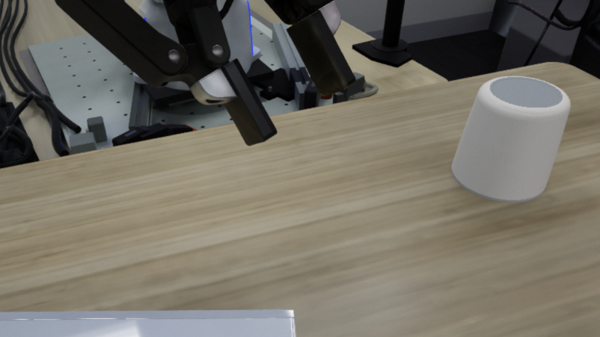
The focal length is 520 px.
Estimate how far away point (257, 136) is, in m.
0.234
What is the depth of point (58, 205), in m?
0.436
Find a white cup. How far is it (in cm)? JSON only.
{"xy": [528, 136], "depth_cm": 37.8}
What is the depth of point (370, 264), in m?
0.368
